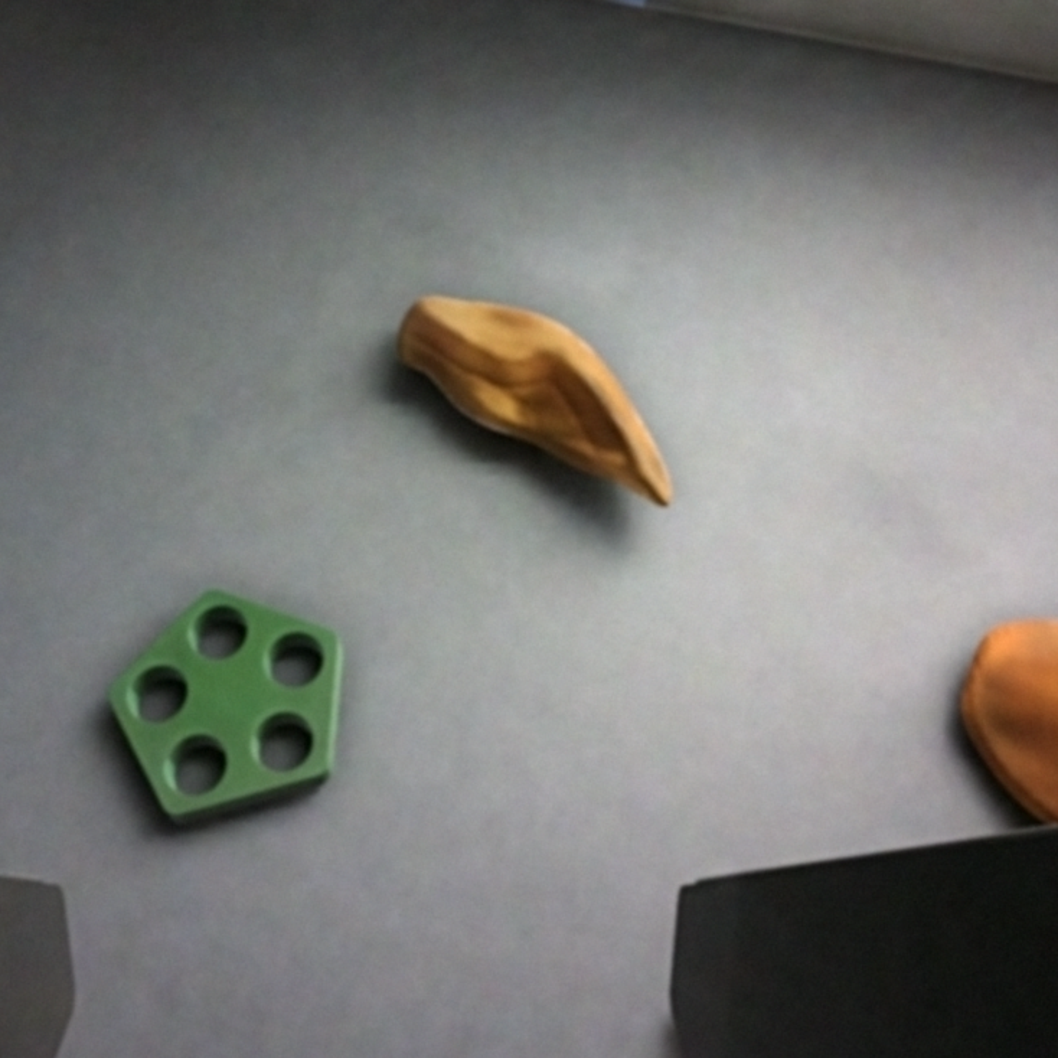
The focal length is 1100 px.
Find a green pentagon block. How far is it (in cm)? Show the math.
Location: (216, 691)
Edges: (122, 728), (341, 666)
Size in the image = √((341 − 122)² + (728 − 666)²) = 228 px
Real size ≈ 4.9 cm
Distance = focal length × real size ÷ size in the image = 1100 × 4.9 ÷ 228 = 23.6 cm
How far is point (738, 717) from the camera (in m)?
0.245
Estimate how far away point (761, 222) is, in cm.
31.9
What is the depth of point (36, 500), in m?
0.276
